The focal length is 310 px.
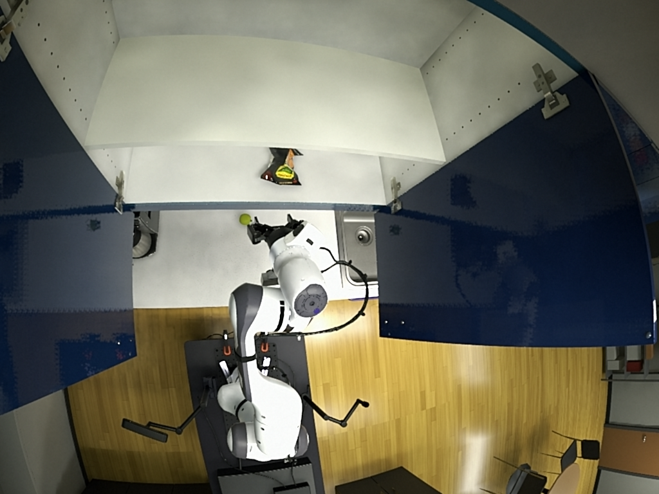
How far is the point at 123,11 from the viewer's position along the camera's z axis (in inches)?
17.48

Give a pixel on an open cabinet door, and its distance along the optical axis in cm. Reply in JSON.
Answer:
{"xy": [501, 275], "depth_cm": 53.9}

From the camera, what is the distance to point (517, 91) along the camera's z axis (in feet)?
1.598

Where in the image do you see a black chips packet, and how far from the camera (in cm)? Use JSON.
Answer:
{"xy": [280, 158], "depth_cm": 89.0}

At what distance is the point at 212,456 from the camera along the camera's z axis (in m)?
1.222

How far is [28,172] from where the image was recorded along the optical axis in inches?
10.65

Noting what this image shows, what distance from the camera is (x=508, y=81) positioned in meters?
0.505

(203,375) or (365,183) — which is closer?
(365,183)

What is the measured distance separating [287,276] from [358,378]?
2.118 metres

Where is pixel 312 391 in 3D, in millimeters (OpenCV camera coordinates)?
(-135, 1140, 2264)

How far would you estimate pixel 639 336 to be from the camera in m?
0.259

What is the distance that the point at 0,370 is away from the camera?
0.608 ft

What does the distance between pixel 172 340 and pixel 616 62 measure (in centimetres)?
258.1

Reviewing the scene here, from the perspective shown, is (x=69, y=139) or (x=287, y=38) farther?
(x=287, y=38)

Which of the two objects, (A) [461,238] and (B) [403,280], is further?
(B) [403,280]

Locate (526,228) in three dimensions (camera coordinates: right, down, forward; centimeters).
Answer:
(35.7, -3.3, 48.4)

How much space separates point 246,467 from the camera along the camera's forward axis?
123.6cm

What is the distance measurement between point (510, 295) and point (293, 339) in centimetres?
116.8

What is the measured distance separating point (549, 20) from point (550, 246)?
35.5 cm
